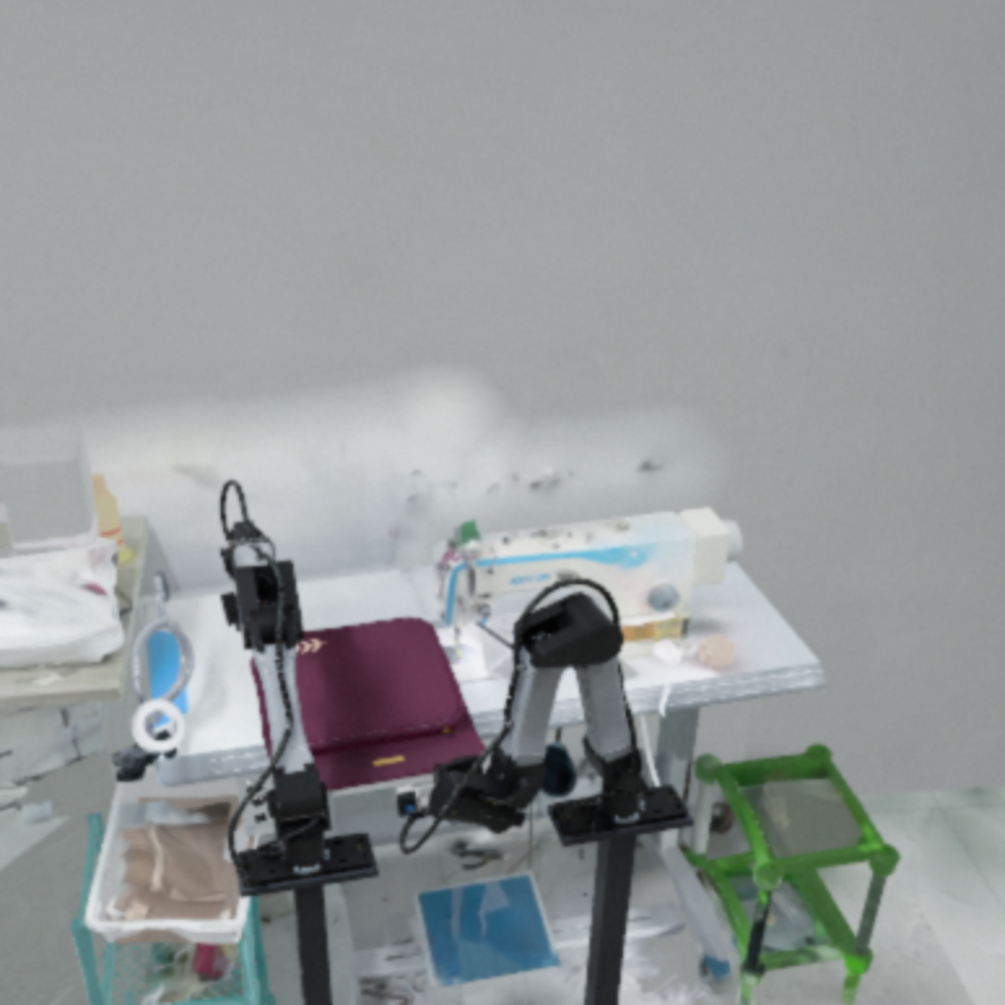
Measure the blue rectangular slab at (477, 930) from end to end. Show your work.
True span ~ 28.0 cm
Endpoints: (421, 942), (547, 916)
Span in the image = sqrt((547 - 421)**2 + (942 - 916)**2) = 129 px
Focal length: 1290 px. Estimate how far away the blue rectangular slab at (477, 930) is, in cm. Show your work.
Distance from the camera = focal length * true span / span in the image = 1290 * 28.0 / 129 = 280.0 cm
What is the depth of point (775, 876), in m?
2.41
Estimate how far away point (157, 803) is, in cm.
237.6
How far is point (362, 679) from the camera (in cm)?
223.4
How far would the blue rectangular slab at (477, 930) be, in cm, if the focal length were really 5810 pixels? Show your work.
Distance from the camera = focal length * true span / span in the image = 5810 * 28.0 / 129 = 1261.1 cm
